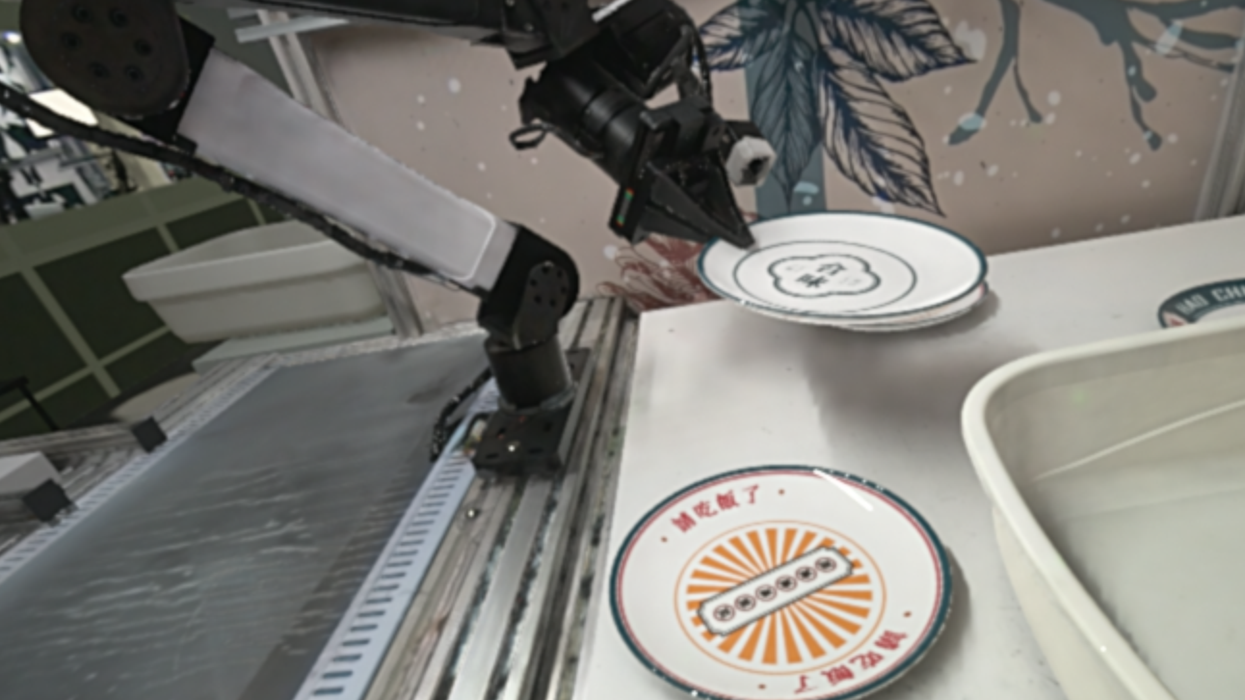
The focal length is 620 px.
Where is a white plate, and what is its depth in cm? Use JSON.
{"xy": [783, 261], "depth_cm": 43.8}
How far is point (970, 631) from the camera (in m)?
0.299
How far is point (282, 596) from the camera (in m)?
0.418
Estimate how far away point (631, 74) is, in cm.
47.2
